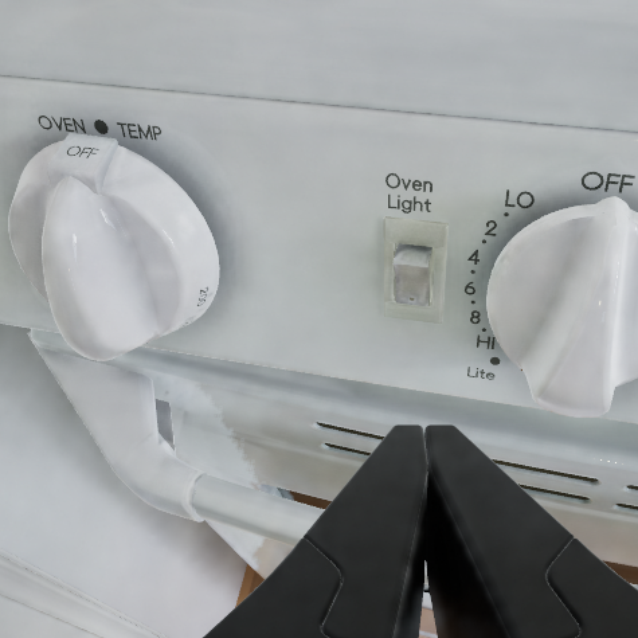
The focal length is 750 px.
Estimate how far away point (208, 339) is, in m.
0.24
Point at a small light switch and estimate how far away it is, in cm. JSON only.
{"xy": [415, 261], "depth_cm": 20.0}
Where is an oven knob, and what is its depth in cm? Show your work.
Location: (141, 281)
Opposite edges: (52, 143), (167, 334)
Span in pixels = √((167 − 52)² + (334 − 143)²) = 223 px
True span ≈ 5.7 cm
Depth = focal length × true span ÷ span in pixels = 750 × 5.7 ÷ 223 = 19.2 cm
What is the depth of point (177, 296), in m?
0.21
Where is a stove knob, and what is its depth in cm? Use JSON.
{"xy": [617, 300], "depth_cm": 16.8}
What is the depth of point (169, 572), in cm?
77.1
